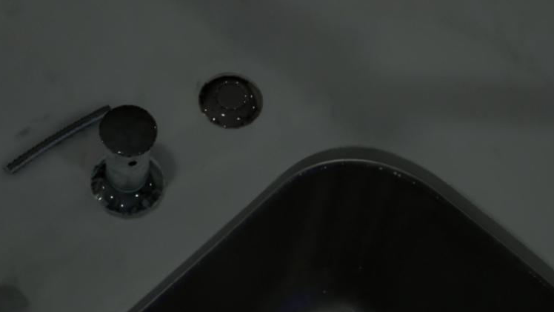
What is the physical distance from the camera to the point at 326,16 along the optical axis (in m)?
1.043

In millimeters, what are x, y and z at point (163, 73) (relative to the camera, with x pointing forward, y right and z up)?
(1004, -84, 61)

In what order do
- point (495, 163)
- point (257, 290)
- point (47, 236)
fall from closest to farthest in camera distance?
point (47, 236) < point (495, 163) < point (257, 290)

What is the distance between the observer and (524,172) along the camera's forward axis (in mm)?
997

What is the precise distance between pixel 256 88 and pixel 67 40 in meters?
0.145

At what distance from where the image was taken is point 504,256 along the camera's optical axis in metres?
0.995

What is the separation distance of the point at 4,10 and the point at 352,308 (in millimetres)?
395

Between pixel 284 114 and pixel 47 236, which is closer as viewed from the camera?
pixel 47 236

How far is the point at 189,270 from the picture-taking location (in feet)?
3.131

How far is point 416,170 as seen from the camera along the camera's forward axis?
998 millimetres

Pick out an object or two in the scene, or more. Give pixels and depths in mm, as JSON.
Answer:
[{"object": "thin curved rod", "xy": [65, 130], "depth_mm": 965}, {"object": "soap dispenser plunger", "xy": [129, 149], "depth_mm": 882}, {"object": "dark round disc", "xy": [238, 95], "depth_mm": 993}]

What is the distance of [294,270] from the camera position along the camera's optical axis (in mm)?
1139

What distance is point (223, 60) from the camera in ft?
3.329

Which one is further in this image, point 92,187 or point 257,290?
point 257,290

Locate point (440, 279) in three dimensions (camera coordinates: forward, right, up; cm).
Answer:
(107.9, 13.0, -9.8)

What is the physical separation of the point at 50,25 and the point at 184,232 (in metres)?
0.195

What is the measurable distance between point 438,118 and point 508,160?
6.0 centimetres

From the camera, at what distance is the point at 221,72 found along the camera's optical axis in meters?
1.009
